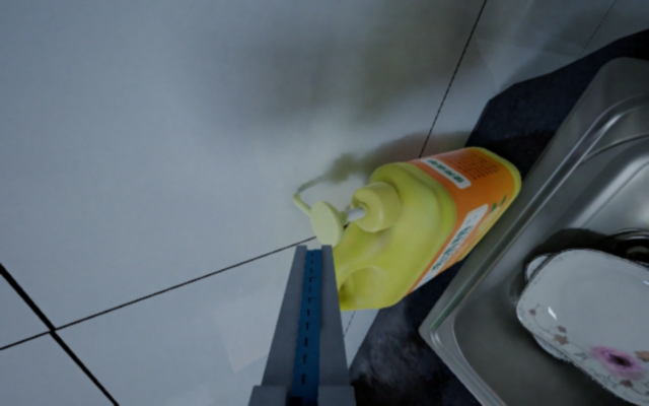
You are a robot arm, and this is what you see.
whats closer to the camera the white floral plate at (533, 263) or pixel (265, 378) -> pixel (265, 378)
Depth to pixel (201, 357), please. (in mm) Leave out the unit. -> 251
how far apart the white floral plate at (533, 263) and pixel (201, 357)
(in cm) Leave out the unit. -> 48.3
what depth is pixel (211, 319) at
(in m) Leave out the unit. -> 0.225
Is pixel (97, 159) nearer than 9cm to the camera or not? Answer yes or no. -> No.
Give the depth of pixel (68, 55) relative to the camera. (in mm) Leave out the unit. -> 91
